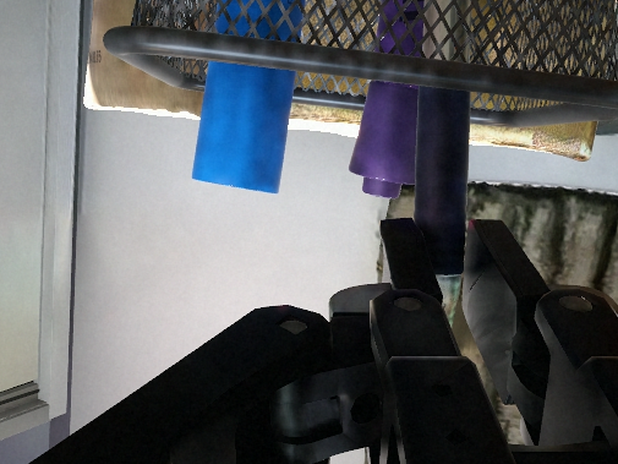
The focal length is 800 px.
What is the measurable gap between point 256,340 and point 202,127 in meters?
0.07

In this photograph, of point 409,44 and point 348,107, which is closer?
point 409,44

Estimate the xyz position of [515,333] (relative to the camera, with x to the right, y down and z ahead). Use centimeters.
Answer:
(3.5, 1.7, 13.5)

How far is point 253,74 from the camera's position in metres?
0.16

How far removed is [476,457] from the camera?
84 mm

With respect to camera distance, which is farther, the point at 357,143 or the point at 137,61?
the point at 357,143

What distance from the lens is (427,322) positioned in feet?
0.39

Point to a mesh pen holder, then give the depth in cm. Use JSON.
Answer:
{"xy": [568, 89], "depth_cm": 13.0}

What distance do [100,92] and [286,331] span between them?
362 mm

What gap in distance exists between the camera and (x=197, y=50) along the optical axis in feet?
0.42

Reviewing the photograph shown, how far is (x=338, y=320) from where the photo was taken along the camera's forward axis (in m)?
0.13

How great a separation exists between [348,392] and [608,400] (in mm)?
40

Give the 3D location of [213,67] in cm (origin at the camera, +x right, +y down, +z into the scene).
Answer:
(-2.0, -3.4, 16.5)

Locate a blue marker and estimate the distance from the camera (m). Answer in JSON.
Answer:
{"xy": [257, 97], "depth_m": 0.162}

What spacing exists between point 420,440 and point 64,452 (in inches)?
1.60

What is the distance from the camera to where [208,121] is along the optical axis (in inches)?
6.47

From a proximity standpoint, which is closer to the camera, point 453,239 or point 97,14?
point 453,239

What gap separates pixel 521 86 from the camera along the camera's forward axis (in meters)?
0.13

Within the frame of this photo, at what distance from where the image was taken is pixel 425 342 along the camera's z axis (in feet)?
0.37
